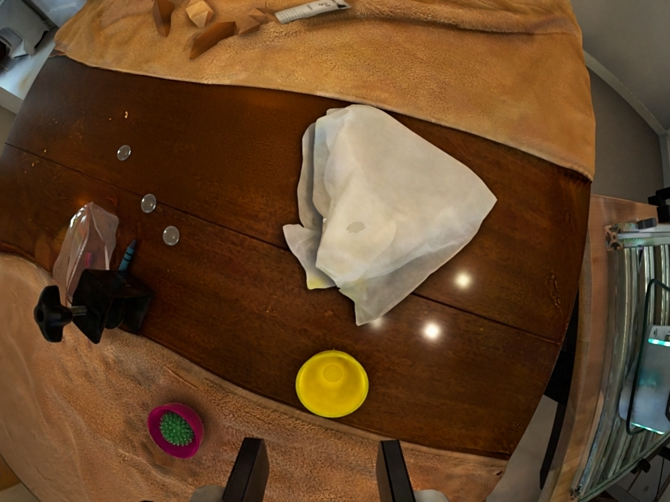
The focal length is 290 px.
Is the black clamp at <103, 295> on the gripper's right or left side? -> To line up with the black clamp at <103, 295>, the gripper must shift left.
fingers to the yellow container at <324, 373> how far
I need it in cm. -> Measured from the fingertips, the yellow container at <324, 373> is 15.4 cm away.
Specify the displacement of the fingertips to the spot at pixel <440, 195>, resolved along the gripper's left-right, up-down and forward-back axes. I need it in cm. -> For the tool tip to get to the spot at pixel <440, 195>, move it 10.1 cm right, 11.7 cm up and 16.2 cm forward.
how do i move the hand so it points straight at the spot at pixel <488, 451>, left/right and up/down
I need it in cm. -> Lining up the fingers on the spot at pixel <488, 451> means moving them 18.2 cm right and 16.3 cm down.
